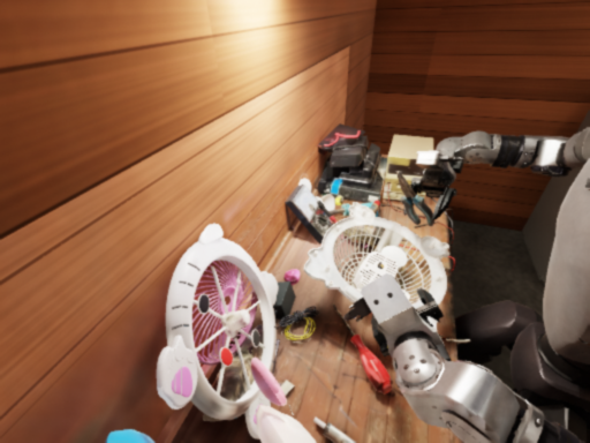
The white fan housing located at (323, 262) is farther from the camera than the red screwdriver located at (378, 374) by 10 centimetres.
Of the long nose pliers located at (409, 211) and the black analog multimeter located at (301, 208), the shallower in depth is the long nose pliers.
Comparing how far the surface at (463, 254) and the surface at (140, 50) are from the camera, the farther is the surface at (463, 254).
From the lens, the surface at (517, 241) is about 181 centimetres away.
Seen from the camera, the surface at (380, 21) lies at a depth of 152 centimetres.
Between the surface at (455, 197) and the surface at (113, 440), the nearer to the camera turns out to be the surface at (113, 440).
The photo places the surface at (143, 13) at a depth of 29 centimetres.
